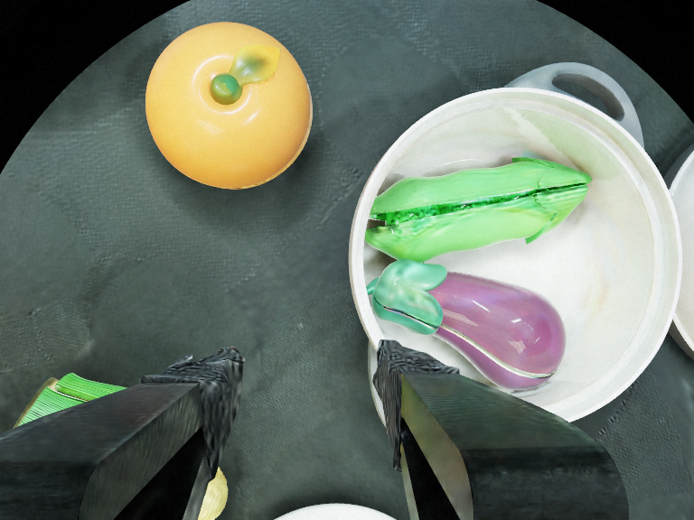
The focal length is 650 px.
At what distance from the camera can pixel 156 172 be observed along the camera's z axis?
262mm

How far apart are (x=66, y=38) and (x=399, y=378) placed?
11.8cm

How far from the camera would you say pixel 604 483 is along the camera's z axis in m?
0.080

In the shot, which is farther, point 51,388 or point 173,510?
point 51,388

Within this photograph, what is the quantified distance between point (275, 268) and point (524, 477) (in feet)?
0.640

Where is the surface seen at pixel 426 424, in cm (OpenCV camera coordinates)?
(1.3, 2.7, 10.6)

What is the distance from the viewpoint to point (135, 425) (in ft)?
0.326

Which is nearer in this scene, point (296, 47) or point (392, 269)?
point (392, 269)

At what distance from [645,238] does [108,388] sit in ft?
0.663

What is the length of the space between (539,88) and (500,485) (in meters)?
0.182

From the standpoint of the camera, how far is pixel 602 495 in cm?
7.9

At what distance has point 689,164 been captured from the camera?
273 mm

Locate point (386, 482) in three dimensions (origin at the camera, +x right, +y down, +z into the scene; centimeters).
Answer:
(1.6, 9.3, 27.1)

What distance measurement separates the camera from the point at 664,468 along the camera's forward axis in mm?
285

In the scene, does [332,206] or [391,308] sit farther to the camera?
[332,206]

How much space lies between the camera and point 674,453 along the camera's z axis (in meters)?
0.286

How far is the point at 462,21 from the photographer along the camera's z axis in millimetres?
278
